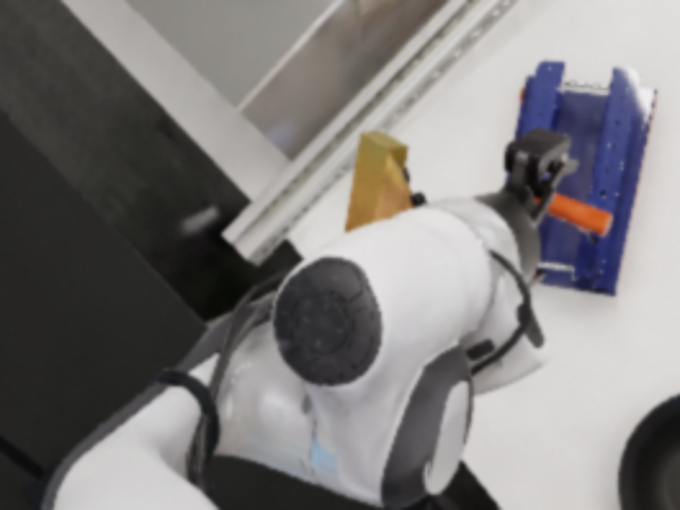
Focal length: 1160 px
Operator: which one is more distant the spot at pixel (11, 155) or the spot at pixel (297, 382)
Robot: spot at pixel (11, 155)
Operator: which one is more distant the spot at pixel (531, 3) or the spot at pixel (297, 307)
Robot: spot at pixel (531, 3)
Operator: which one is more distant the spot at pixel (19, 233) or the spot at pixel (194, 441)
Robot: spot at pixel (19, 233)
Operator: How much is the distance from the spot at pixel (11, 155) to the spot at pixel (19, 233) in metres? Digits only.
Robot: 0.088
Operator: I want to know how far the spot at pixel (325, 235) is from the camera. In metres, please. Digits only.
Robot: 1.175
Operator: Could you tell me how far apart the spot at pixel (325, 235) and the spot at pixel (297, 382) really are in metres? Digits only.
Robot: 0.484
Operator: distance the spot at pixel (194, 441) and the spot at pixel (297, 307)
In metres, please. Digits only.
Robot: 0.108
